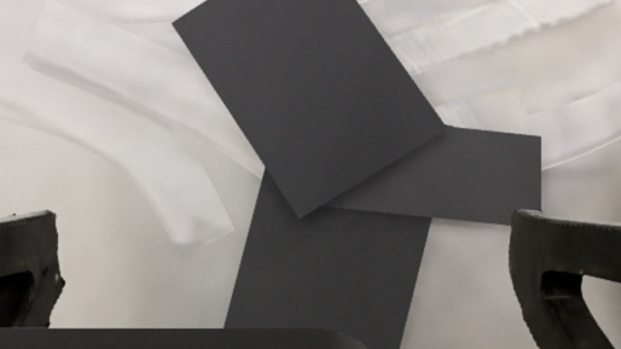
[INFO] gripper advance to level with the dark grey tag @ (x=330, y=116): 120 millimetres
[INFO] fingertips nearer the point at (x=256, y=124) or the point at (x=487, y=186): the point at (x=256, y=124)
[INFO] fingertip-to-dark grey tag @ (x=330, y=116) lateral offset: 24 millimetres right
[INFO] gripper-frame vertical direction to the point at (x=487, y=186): down
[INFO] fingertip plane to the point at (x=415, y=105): 121 millimetres
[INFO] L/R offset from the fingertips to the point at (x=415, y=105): 58 millimetres right
